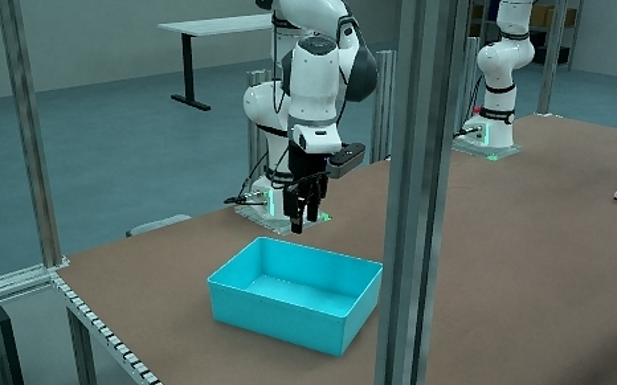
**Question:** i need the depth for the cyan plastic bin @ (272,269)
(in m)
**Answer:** 1.56

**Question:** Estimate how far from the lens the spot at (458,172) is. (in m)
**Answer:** 2.30

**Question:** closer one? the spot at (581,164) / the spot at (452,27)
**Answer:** spot at (452,27)

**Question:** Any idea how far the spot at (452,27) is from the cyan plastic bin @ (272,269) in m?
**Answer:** 1.09

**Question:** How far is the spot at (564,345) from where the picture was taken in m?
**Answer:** 1.33

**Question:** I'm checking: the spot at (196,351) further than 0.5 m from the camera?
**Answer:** yes

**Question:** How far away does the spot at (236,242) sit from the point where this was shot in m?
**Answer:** 1.75

